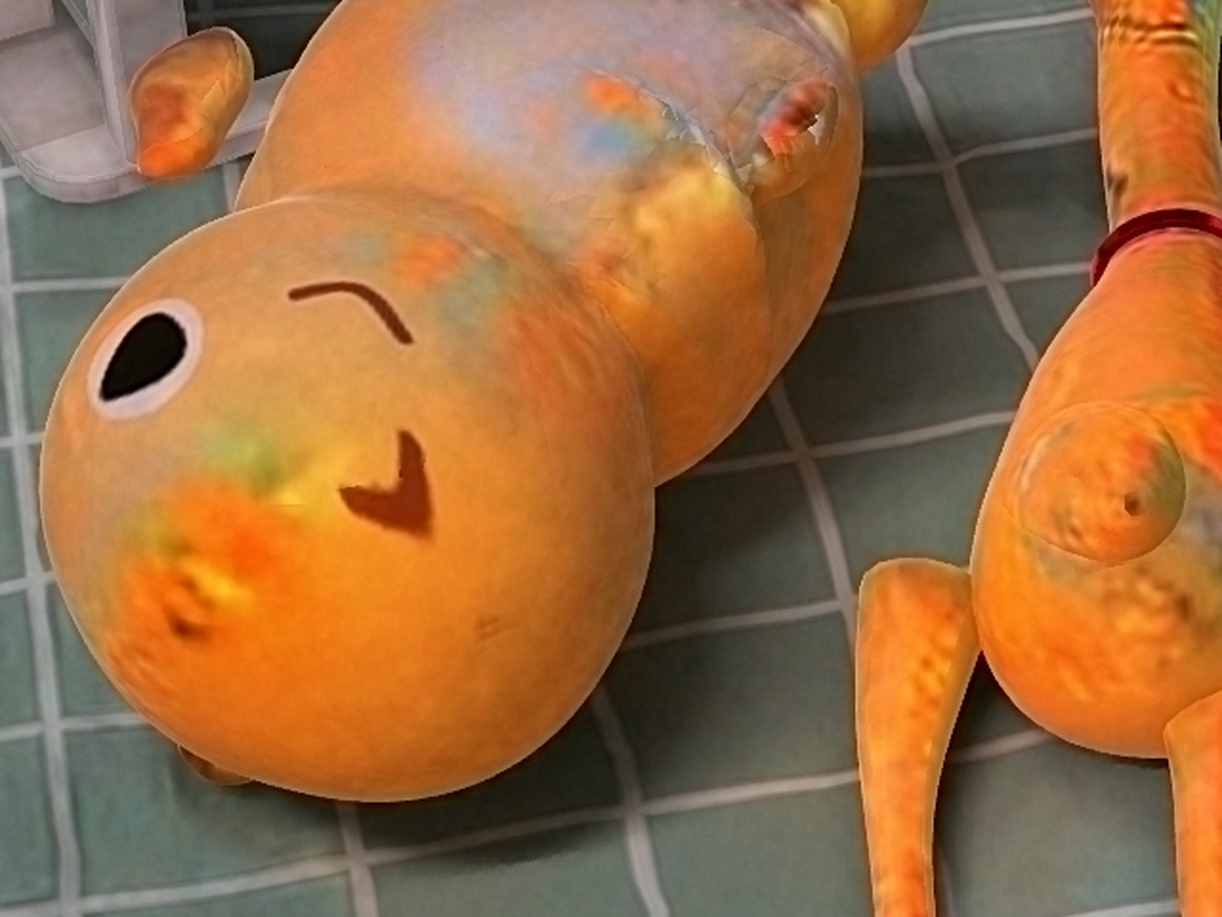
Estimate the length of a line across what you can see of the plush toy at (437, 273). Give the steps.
Actual size: about 9.5 cm
Edges: (250, 162), (720, 443)
Apparent size = sqrt((720 - 250)^2 + (443 - 162)^2) = 548 px
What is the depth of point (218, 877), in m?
0.66
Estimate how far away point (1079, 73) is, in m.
0.82
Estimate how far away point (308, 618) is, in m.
0.61
